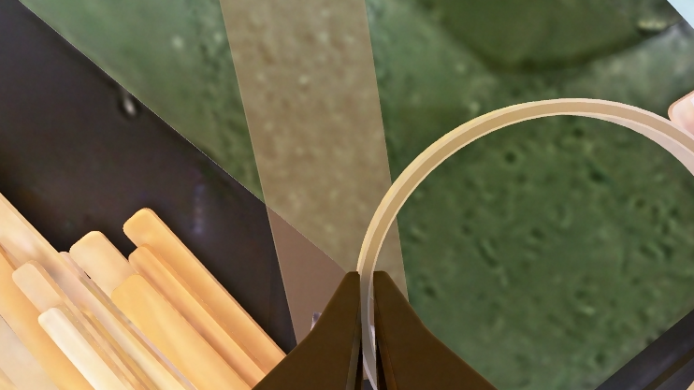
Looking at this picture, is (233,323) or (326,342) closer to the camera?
(326,342)

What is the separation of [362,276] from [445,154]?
0.109ft

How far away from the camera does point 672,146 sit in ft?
0.358

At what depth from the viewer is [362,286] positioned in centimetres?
11.1

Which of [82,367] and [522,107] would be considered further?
[82,367]

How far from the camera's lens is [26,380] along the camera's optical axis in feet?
0.488

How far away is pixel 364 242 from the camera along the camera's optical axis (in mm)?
114

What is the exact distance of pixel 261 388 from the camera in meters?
0.064

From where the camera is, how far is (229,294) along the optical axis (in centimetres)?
15.1

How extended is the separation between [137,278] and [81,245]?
19mm

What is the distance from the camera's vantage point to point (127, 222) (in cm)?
14.6

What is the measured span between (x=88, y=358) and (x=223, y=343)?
1.51 inches

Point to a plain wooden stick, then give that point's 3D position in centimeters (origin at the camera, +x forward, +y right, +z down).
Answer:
[142, 296], at (14.7, -6.2, 3.0)

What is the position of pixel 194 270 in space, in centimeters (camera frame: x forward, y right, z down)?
(14.9, -4.7, 2.3)

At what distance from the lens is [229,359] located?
152 mm

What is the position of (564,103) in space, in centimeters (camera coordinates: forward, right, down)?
(10.5, 4.7, -2.0)

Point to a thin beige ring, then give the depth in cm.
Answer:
[384,215], 10.9 cm

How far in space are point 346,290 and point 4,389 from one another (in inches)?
5.07

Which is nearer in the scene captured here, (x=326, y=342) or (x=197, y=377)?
(x=326, y=342)
